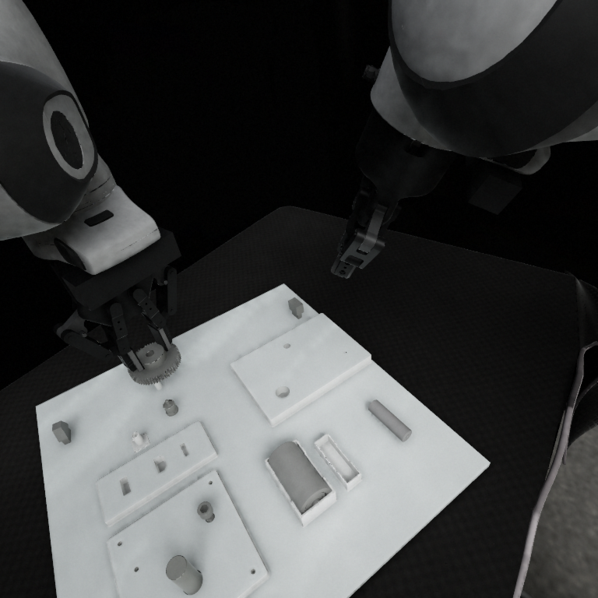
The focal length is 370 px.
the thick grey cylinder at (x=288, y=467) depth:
0.349 m.
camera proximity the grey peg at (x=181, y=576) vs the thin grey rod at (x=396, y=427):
The grey peg.
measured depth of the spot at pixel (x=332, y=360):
0.467 m.
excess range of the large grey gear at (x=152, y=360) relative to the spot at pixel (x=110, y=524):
0.086 m.
